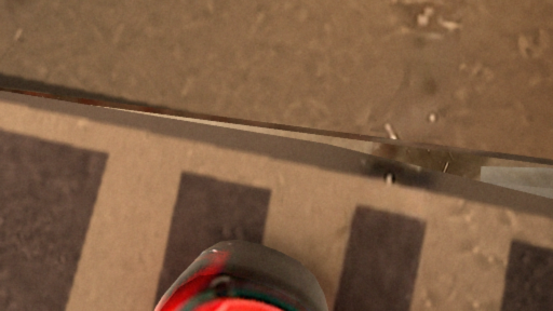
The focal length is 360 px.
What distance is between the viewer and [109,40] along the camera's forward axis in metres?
0.161

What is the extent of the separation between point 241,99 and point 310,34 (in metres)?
0.042

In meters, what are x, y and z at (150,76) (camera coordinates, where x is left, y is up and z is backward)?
(0.057, 0.036, -0.160)

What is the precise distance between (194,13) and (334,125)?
0.080 m

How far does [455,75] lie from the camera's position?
0.155 meters

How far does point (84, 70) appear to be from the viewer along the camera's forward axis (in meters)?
0.161

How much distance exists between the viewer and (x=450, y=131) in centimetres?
15.4

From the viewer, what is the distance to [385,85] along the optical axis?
15.6 centimetres

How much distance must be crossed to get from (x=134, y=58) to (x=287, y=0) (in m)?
0.074

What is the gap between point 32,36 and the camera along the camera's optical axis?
0.162m

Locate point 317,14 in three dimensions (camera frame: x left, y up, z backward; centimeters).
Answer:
(-1.8, 6.2, -15.8)

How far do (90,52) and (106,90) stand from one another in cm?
1.9

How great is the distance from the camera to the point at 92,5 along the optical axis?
161 mm

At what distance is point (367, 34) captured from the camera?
157 mm

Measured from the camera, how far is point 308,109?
0.157 metres

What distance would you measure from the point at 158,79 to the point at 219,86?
0.028 m

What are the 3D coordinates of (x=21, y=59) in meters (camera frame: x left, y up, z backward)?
(0.116, 0.044, -0.162)

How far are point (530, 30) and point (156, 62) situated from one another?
0.165m
